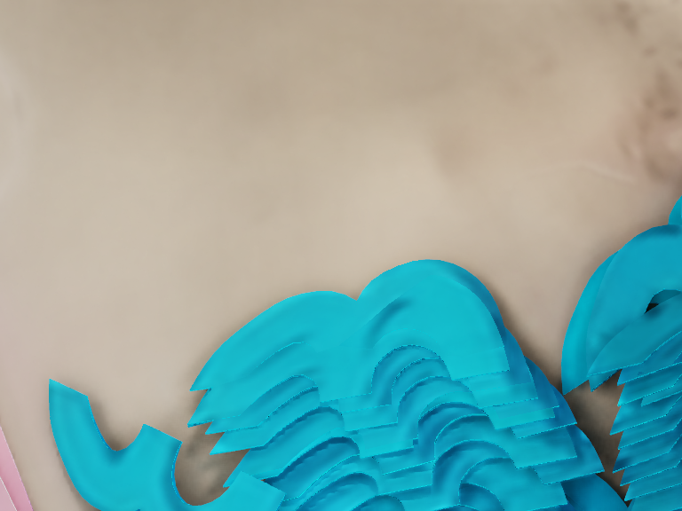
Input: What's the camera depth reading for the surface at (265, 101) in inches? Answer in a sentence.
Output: The distance from the camera to the surface at (265, 101) is 21.6 inches.
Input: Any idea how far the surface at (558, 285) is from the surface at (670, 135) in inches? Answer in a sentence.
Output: The segment joining the surface at (558, 285) and the surface at (670, 135) has a length of 2.4 inches.
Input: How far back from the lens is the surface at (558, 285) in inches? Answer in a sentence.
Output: The surface at (558, 285) has a depth from the camera of 19.8 inches.
